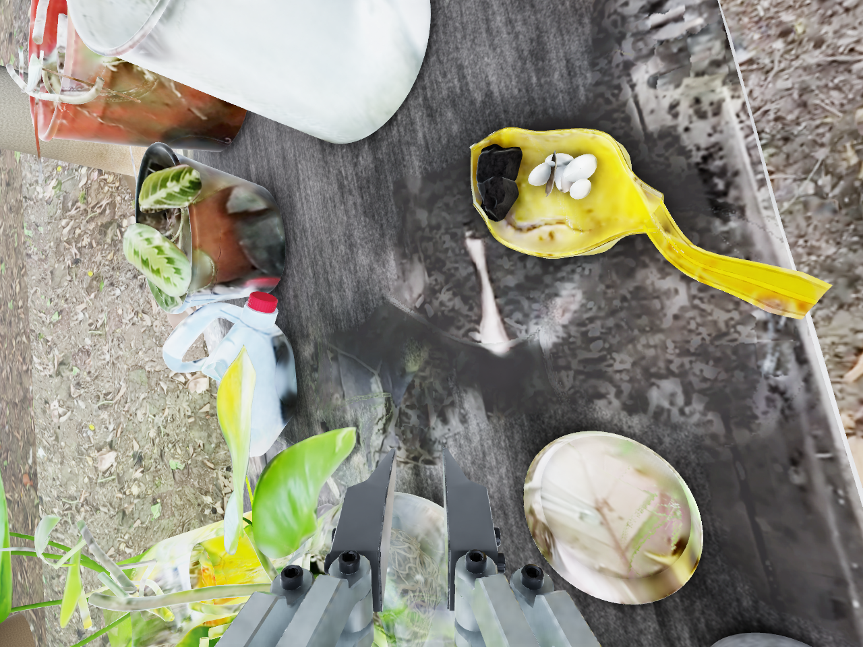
the potted prayer plant at column 209, row 228, width
[A] 9.5 cm [B] 17.6 cm
[B]
Judging from the image, how far is the yellow scoop at column 613, row 194 from the potted prayer plant at column 209, row 228?
[A] 36.2 cm [B] 163.2 cm [C] 346.3 cm [D] 76.9 cm
[A]
